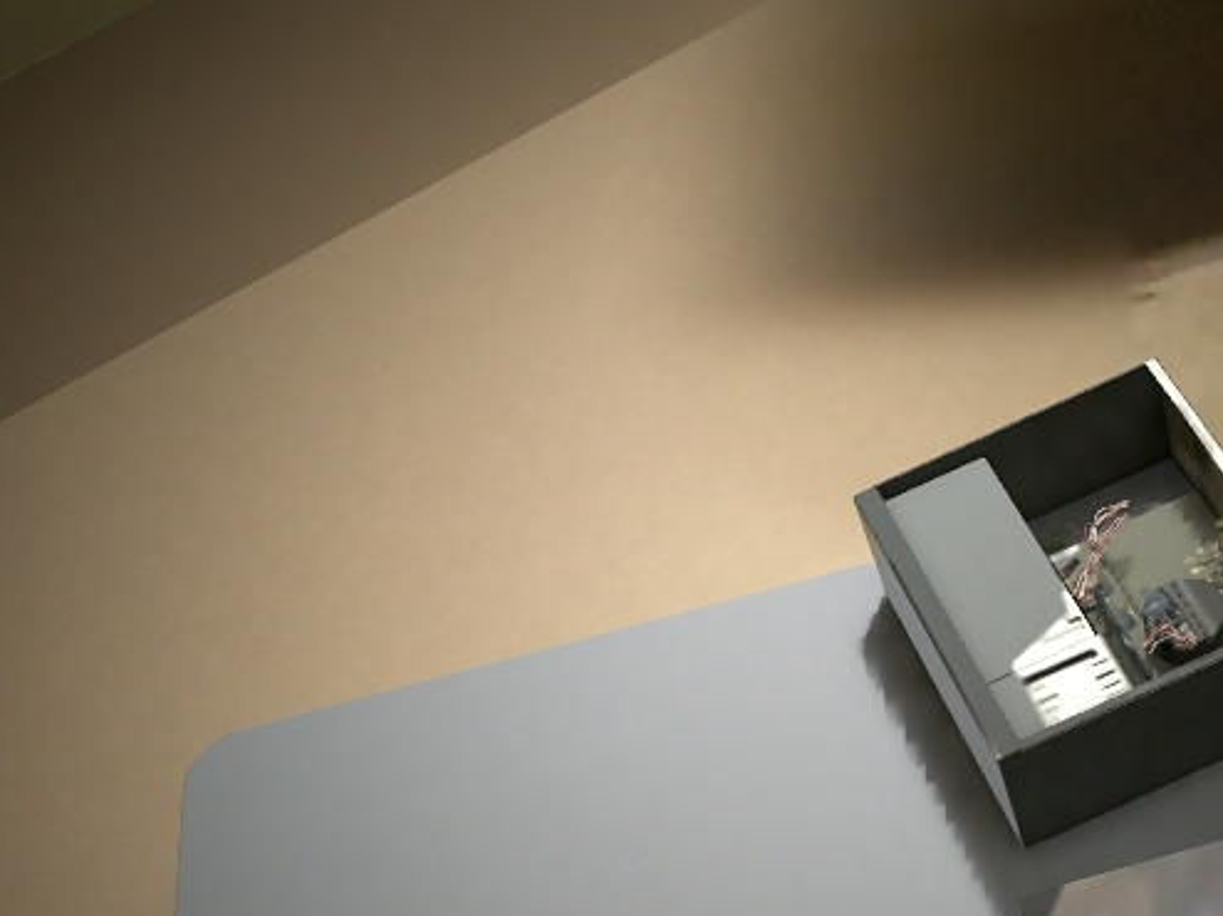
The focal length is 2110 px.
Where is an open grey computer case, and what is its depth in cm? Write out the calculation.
Pixel: (1063, 563)
Endpoints: (1028, 416), (1193, 774)
Size in the image = sqrt((1193 - 1028)**2 + (774 - 416)**2) = 394 px
Actual size ~ 44.9 cm
Depth = focal length * actual size / size in the image = 2110 * 44.9 / 394 = 240.5 cm
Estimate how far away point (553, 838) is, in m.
2.40
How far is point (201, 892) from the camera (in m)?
2.49
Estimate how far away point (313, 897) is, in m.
2.44
